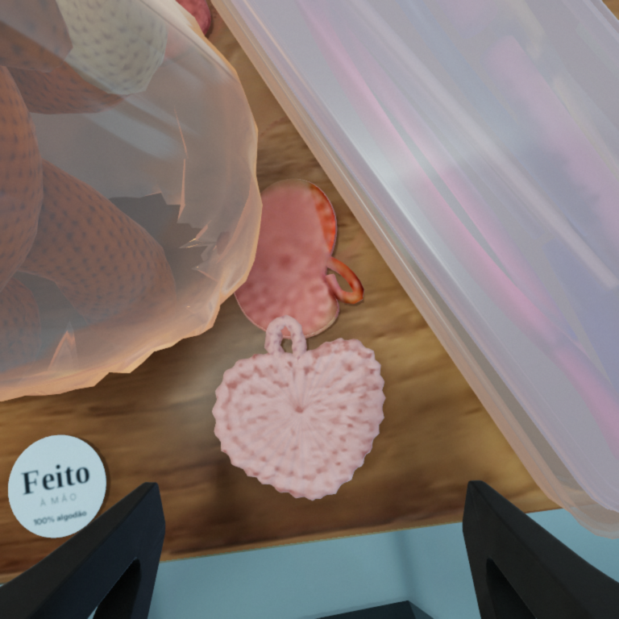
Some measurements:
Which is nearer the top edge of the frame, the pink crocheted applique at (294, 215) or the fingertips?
the pink crocheted applique at (294, 215)
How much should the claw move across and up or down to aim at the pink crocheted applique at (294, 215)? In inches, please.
0.2in left, then 1.9in up
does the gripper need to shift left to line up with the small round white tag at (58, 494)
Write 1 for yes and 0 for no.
1
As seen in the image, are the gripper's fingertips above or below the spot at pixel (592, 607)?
above
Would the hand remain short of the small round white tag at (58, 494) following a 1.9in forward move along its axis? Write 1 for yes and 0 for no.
0
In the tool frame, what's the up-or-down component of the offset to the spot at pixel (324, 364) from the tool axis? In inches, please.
0.4in up
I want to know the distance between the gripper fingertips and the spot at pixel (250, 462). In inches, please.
1.5in
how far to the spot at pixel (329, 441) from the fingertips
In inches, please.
1.4in
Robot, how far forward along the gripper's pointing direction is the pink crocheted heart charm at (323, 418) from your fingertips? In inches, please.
1.4in
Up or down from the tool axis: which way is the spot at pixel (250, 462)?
down
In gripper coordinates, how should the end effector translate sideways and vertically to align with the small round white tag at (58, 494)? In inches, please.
2.9in left, then 1.0in down
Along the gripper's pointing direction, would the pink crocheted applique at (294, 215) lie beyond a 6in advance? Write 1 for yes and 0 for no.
0
